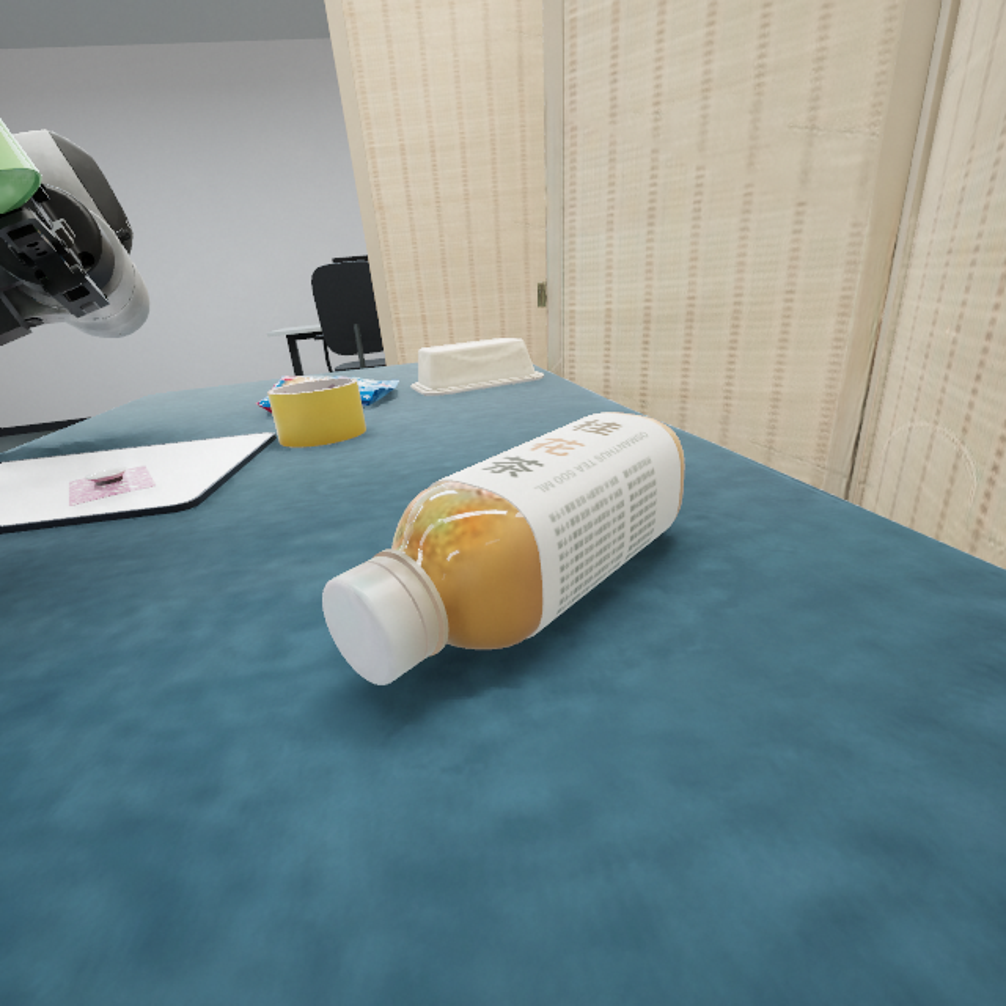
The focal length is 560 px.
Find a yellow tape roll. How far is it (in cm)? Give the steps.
Position in the image: (323, 425)
Edges: (273, 421), (361, 404)
Span in the image = √((361 − 273)² + (421 − 404)²) = 90 px
True span ≈ 8.4 cm
Depth = focal length × true span ÷ span in the image = 560 × 8.4 ÷ 90 = 52.3 cm
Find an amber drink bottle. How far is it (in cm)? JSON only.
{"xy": [561, 541], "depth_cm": 19.8}
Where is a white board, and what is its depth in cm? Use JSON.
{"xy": [41, 483], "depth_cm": 48.2}
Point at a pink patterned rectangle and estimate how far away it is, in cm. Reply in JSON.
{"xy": [128, 481], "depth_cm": 45.2}
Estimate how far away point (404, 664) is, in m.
0.170
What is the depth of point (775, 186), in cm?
69.4
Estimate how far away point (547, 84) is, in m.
0.823
